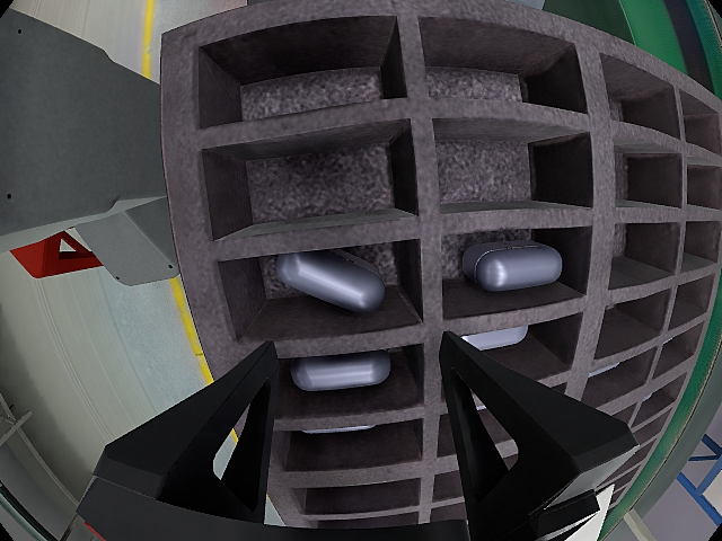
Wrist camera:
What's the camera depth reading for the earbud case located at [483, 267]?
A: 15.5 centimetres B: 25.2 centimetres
A: 15.5 centimetres
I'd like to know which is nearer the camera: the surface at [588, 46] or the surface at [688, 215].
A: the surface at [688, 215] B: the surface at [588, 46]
B: the surface at [588, 46]
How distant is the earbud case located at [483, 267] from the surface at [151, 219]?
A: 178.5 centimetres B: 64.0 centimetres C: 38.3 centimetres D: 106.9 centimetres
B: 64.0 centimetres
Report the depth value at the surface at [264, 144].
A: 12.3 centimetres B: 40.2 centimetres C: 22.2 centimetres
A: 12.3 centimetres
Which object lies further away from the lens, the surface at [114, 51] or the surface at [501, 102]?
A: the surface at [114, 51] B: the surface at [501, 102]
A: the surface at [114, 51]
